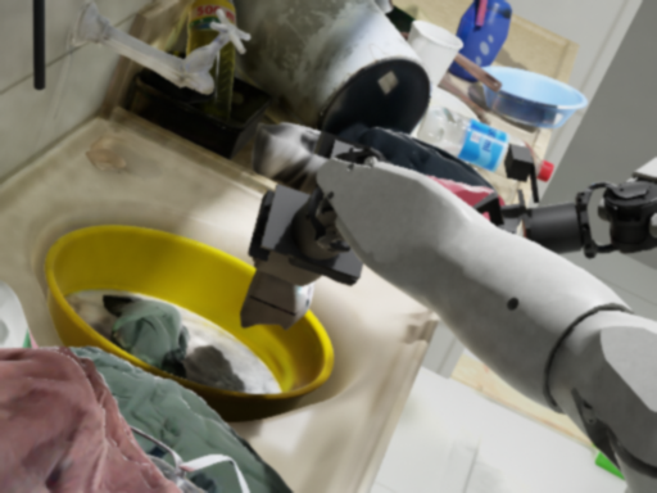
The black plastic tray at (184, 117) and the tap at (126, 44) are twenty-nine centimetres apart.
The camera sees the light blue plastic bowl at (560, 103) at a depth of two hundred seventy-seven centimetres.
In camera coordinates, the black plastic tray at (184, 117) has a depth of one hundred ninety-nine centimetres.
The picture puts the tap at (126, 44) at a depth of one hundred seventy-one centimetres.
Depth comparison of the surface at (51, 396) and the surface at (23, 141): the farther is the surface at (23, 141).
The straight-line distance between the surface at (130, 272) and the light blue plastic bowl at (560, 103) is one hundred sixteen centimetres.
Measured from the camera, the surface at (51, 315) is one hundred sixty-six centimetres away.
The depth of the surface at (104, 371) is one hundred twenty-nine centimetres.
